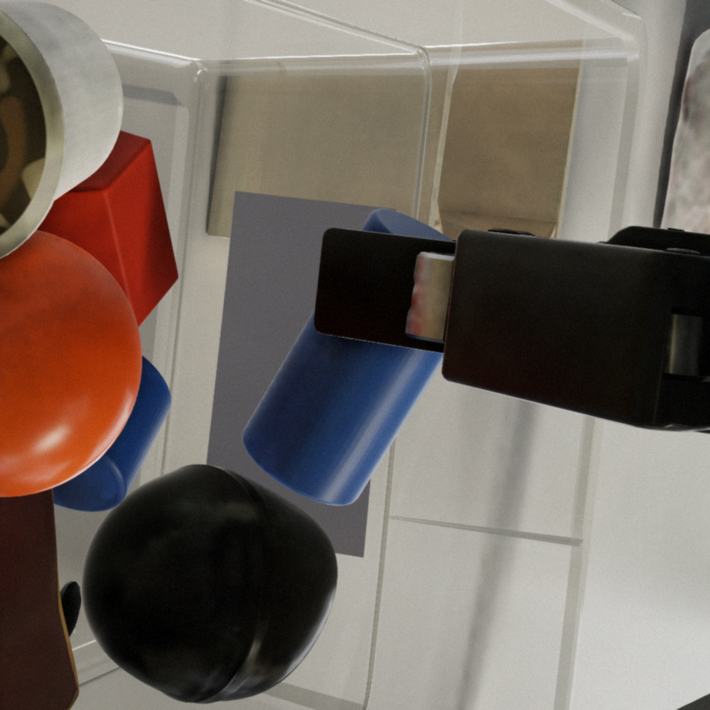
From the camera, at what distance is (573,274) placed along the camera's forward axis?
28.8 centimetres

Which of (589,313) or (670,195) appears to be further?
(670,195)

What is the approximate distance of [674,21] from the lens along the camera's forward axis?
38.53 inches

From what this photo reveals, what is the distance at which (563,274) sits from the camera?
0.953 ft

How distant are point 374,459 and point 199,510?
0.205 feet

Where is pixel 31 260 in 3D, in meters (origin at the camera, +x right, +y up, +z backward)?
(-0.059, 0.017, -0.328)

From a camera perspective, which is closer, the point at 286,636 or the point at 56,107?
the point at 56,107

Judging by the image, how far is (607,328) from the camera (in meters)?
0.28

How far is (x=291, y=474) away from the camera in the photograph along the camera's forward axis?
373 millimetres

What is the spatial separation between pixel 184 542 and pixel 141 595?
0.051 ft

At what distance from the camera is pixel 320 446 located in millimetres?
371

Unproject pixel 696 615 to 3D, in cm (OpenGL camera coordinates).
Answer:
(25.0, -19.1, -131.6)

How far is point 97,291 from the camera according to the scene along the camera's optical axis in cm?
33.2

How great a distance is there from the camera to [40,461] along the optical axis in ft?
1.08

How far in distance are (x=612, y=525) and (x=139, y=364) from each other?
2.294ft

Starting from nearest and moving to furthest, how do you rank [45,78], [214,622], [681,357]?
[681,357] → [45,78] → [214,622]

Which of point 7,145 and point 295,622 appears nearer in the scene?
point 7,145

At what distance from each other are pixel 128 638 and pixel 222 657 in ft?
0.07

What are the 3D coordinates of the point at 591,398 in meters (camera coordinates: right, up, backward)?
(0.037, -0.007, -0.283)

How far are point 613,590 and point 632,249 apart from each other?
78.0 cm

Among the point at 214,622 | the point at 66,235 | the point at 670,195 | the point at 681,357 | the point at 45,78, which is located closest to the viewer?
the point at 681,357

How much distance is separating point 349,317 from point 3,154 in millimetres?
82

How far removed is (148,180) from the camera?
0.37 m
